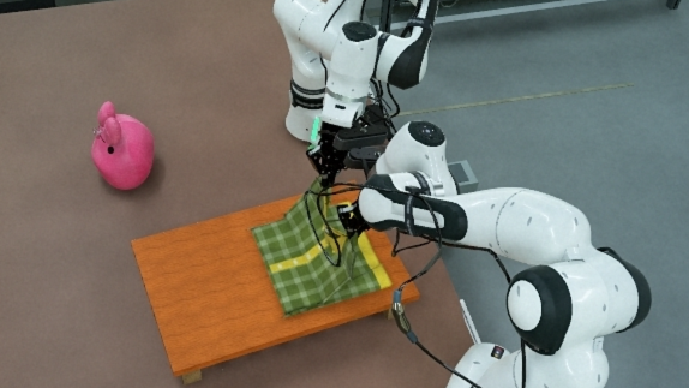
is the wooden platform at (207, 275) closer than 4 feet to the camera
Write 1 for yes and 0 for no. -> 0
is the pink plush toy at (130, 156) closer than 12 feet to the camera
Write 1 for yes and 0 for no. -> 1
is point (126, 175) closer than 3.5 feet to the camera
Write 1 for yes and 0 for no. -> 0
